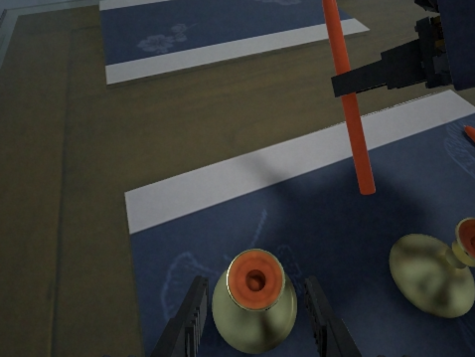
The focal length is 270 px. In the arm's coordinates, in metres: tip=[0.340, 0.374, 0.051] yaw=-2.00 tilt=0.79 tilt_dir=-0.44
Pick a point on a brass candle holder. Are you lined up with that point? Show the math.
Brass candle holder: pixel (263, 301)
Where the gripper would land if it went straight down: (255, 295)
Error right in the picture ≈ 0.005 m
Error up in the picture ≈ -0.003 m
Picture right, in the arm's axes = (cos(yaw), sin(yaw)) = (cos(-2.00), sin(-2.00)) = (-0.416, -0.909)
Picture up, in the arm's axes = (-sin(yaw), cos(yaw)) = (0.909, -0.416)
Move = error right × picture right + error up × picture up = 0.005 × (-0.416, -0.909) + (-0.003) × (0.909, -0.416) = (-0.005, -0.003) m
New position = tip + move = (0.340, 0.374) + (-0.005, -0.003) = (0.335, 0.371) m
Length of the move = √((-0.005)² + (-0.003)²) = 0.006 m
Lined up (within 0.02 m)? 0.006 < 0.02, so yes
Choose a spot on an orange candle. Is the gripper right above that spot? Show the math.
Orange candle: pixel (357, 132)
Where the gripper would land if it went straight down: (255, 295)
Error right in the picture ≈ 0.079 m
Error up in the picture ≈ 0.110 m
Picture right, in the arm's axes = (cos(yaw), sin(yaw)) = (cos(-2.00), sin(-2.00)) = (-0.416, -0.909)
Picture up, in the arm's axes = (-sin(yaw), cos(yaw)) = (0.909, -0.416)
Move = error right × picture right + error up × picture up = 0.079 × (-0.416, -0.909) + 0.110 × (0.909, -0.416) = (0.067, -0.118) m
New position = tip + move = (0.340, 0.374) + (0.067, -0.118) = (0.407, 0.256) m
Length of the move = √(0.067² + (-0.118)²) = 0.136 m
Lined up (within 0.02 m)? 0.136 ≥ 0.02, so no
